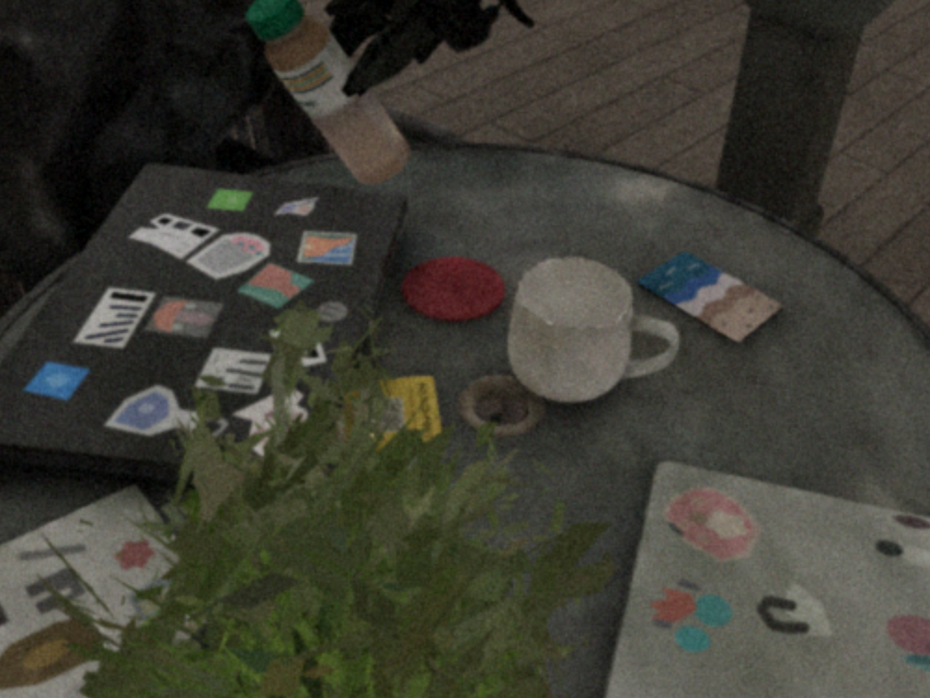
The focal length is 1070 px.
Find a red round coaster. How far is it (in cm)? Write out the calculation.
Position in the image: (464, 289)
Edges: (402, 289), (505, 289)
Span in the image = 505 - 402 = 103 px
Physical span ~ 8.9 cm
Depth = focal length * physical span / span in the image = 1070 * 8.9 / 103 = 92.5 cm
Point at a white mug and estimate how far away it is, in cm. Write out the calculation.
Position in the image: (568, 347)
Edges: (555, 258), (611, 388)
Span in the image = sqrt((611 - 555)**2 + (388 - 258)**2) = 142 px
Physical span ~ 11.1 cm
Depth = focal length * physical span / span in the image = 1070 * 11.1 / 142 = 83.6 cm
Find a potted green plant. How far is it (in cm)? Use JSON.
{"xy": [307, 602], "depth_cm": 42.8}
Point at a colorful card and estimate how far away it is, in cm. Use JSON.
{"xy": [694, 289], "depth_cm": 97.0}
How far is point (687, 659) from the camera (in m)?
0.65
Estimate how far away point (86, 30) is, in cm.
104.1
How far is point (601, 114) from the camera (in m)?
2.77
